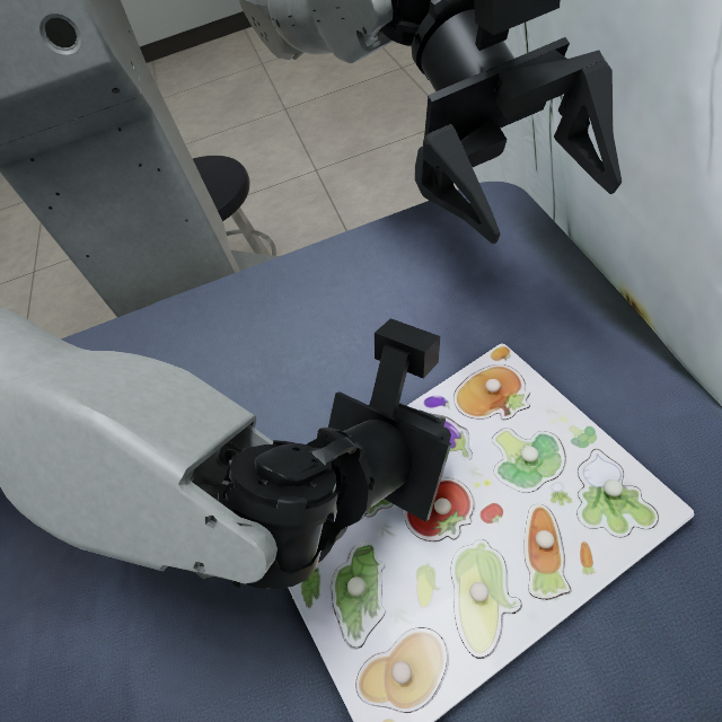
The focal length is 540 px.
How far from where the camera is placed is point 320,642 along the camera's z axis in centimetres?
41.1

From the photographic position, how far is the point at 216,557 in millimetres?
282

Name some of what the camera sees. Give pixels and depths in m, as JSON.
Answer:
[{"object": "white vegetable puzzle board", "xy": [595, 555], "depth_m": 0.414}]

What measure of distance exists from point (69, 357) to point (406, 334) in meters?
0.220

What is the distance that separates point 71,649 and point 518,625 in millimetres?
367

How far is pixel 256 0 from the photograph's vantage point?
0.693m

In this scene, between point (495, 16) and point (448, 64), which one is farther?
point (448, 64)

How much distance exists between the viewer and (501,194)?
2.334 ft

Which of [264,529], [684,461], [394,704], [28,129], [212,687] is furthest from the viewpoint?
[28,129]

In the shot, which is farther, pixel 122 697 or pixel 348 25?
pixel 348 25

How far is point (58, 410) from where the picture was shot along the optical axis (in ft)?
0.937

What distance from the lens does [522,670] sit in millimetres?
384

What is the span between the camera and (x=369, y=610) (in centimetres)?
42.0

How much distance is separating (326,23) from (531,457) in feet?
1.452

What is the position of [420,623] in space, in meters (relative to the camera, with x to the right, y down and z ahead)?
(0.045, 0.198, 0.408)

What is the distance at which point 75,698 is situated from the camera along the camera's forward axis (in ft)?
1.414

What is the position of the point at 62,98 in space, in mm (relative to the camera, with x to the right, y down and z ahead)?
(-292, -256, 529)

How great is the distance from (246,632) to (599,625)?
0.887 ft
